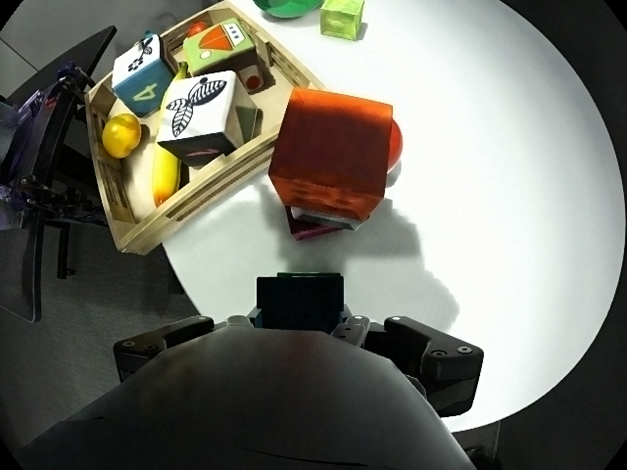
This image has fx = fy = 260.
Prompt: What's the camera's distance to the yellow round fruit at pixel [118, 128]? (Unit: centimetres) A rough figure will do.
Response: about 24 cm

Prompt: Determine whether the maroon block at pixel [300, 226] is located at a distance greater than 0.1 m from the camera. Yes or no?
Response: yes

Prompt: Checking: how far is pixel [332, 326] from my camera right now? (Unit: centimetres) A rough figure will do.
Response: about 15 cm

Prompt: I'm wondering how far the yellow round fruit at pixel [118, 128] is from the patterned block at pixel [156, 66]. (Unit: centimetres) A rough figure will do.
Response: about 9 cm

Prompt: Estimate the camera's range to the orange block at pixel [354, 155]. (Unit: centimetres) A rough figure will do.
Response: about 12 cm

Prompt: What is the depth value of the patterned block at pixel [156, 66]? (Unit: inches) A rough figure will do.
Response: about 9 in

